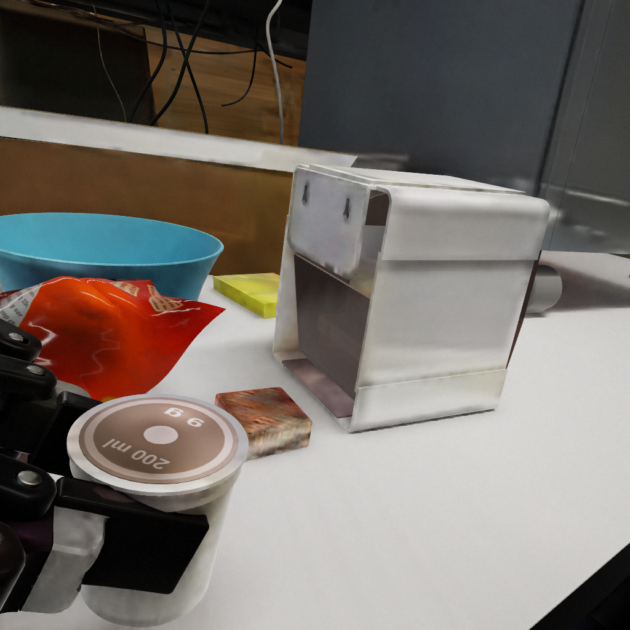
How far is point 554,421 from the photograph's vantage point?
1.194ft

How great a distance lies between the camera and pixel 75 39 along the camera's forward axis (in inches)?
62.39

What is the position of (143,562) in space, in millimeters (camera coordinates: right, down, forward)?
(-40, 58, 128)

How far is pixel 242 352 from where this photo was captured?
0.41m

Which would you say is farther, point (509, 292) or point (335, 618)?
point (509, 292)

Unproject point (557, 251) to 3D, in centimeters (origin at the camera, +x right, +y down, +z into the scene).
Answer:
(47.3, -12.3, 106.7)

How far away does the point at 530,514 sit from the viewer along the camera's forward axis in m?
0.27

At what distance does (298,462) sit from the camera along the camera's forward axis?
281mm

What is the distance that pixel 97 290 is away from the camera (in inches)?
9.95

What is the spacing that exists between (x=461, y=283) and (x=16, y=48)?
1.62 m

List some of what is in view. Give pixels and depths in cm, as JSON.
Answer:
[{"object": "white box", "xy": [357, 283], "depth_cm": 41.3}]

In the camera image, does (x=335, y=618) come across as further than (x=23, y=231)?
No

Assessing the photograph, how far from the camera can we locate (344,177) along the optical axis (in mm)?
309

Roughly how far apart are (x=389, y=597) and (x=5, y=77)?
168.4 centimetres

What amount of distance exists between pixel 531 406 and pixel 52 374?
32.4cm

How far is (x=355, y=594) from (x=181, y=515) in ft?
0.35

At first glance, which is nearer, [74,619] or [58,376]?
[74,619]

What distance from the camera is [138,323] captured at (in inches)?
10.08
